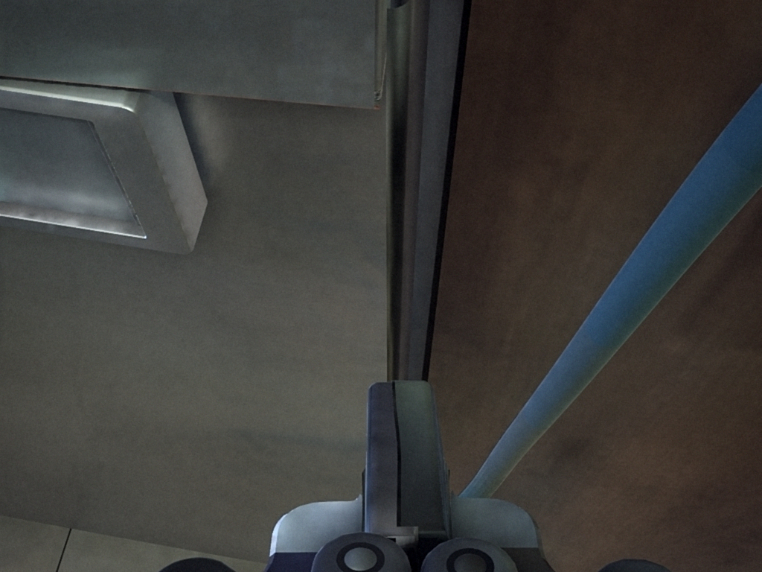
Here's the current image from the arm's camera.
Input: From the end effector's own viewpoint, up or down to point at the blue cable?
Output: up
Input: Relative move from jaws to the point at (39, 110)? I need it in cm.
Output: 6.2 left / 4.9 up / 2.2 forward
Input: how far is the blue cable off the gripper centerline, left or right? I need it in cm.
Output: 3.8 right
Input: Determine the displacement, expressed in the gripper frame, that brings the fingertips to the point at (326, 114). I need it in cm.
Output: 1.4 left / 4.4 up / 3.4 forward
